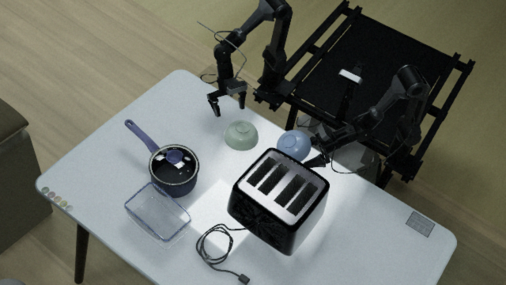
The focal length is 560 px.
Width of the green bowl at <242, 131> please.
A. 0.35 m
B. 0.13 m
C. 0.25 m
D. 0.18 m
B. 0.13 m
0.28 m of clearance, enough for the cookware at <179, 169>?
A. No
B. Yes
B. Yes
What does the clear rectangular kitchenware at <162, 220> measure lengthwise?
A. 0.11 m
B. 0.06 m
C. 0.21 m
C. 0.21 m
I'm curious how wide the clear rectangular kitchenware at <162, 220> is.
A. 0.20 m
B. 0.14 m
B. 0.14 m
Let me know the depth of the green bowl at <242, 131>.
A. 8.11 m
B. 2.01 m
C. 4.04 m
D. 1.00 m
B. 2.01 m
